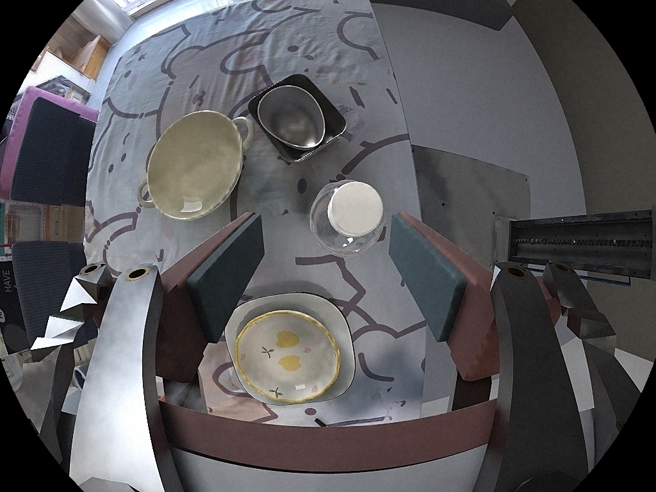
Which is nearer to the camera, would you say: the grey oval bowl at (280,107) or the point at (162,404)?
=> the point at (162,404)
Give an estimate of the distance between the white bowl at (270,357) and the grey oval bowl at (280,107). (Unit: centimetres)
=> approx. 39.5 cm
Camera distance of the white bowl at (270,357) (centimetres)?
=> approx. 33.4 cm
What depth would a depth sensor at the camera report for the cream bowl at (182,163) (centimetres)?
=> approx. 33.5 cm
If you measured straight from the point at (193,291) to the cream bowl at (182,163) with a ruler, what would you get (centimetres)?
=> approx. 38.9 cm
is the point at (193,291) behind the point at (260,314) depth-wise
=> nope
